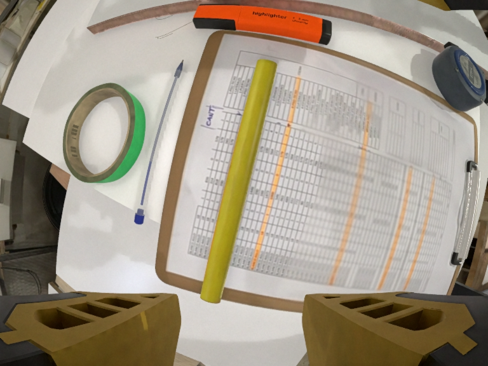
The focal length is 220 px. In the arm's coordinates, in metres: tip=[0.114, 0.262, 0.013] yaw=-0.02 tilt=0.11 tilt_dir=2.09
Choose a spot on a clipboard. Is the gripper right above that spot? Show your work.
Clipboard: pixel (362, 197)
Where the gripper would land: (249, 249)
Gap right in the image: about 0.090 m
Gap up in the image: about 0.038 m
Image right, in the arm's axes = (cos(yaw), sin(yaw)) = (cos(-0.02), sin(-0.02)) = (1.000, -0.020)
Image up, in the arm's axes = (-sin(yaw), cos(yaw)) = (0.020, 1.000)
Move = gap right * image right + gap up * image up = 0.090 * (1.000, -0.020) + 0.038 * (0.020, 1.000) = (0.091, 0.036) m
Target = tip + move = (0.114, 0.262) + (0.091, 0.036) = (0.205, 0.298) m
Length of the move = sqrt(0.091^2 + 0.036^2) = 0.098 m
Lined up (within 0.02 m)? 0.098 >= 0.02, so no
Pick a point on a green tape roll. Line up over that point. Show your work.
Green tape roll: pixel (134, 126)
Where the gripper would land: (249, 249)
Gap right in the image: about -0.088 m
Gap up in the image: about 0.093 m
Image right, in the arm's axes = (cos(yaw), sin(yaw)) = (cos(-0.02), sin(-0.02)) = (1.000, -0.020)
Image up, in the arm's axes = (-sin(yaw), cos(yaw)) = (0.020, 1.000)
Move = gap right * image right + gap up * image up = -0.088 * (1.000, -0.020) + 0.093 * (0.020, 1.000) = (-0.086, 0.095) m
Target = tip + move = (0.114, 0.262) + (-0.086, 0.095) = (0.028, 0.357) m
Length of the move = sqrt((-0.086)^2 + 0.095^2) = 0.128 m
Lined up to begin with (within 0.02 m)? 0.128 >= 0.02, so no
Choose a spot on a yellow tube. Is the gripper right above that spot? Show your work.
Yellow tube: pixel (261, 101)
Where the gripper would land: (249, 249)
Gap right in the image: about 0.010 m
Gap up in the image: about 0.110 m
Image right, in the arm's axes = (cos(yaw), sin(yaw)) = (cos(-0.02), sin(-0.02)) = (1.000, -0.020)
Image up, in the arm's axes = (-sin(yaw), cos(yaw)) = (0.020, 1.000)
Move = gap right * image right + gap up * image up = 0.010 * (1.000, -0.020) + 0.110 * (0.020, 1.000) = (0.012, 0.110) m
Target = tip + move = (0.114, 0.262) + (0.012, 0.110) = (0.126, 0.372) m
Length of the move = sqrt(0.012^2 + 0.110^2) = 0.111 m
Lined up (within 0.02 m)? 0.111 >= 0.02, so no
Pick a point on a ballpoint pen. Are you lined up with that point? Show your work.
Ballpoint pen: pixel (162, 119)
Where the gripper would land: (249, 249)
Gap right in the image: about -0.068 m
Gap up in the image: about 0.101 m
Image right, in the arm's axes = (cos(yaw), sin(yaw)) = (cos(-0.02), sin(-0.02)) = (1.000, -0.020)
Image up, in the arm's axes = (-sin(yaw), cos(yaw)) = (0.020, 1.000)
Move = gap right * image right + gap up * image up = -0.068 * (1.000, -0.020) + 0.101 * (0.020, 1.000) = (-0.066, 0.102) m
Target = tip + move = (0.114, 0.262) + (-0.066, 0.102) = (0.048, 0.364) m
Length of the move = sqrt((-0.066)^2 + 0.102^2) = 0.121 m
Lined up (within 0.02 m)? 0.121 >= 0.02, so no
